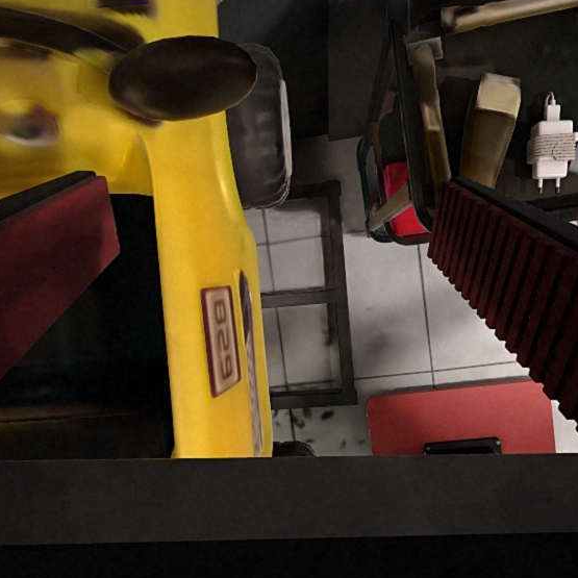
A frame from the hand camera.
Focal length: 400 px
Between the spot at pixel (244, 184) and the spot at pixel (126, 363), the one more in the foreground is the spot at pixel (244, 184).
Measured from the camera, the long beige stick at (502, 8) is 42.4 cm away.
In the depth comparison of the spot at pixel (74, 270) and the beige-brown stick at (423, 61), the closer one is the spot at pixel (74, 270).
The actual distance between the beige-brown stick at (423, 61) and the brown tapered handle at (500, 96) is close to 9.0 cm.
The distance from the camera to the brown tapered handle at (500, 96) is 41.7 cm.
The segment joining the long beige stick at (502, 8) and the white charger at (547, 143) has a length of 15.0 cm.
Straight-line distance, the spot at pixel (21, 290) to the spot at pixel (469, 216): 9.1 cm.
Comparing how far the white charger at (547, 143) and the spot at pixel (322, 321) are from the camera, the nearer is the white charger at (547, 143).
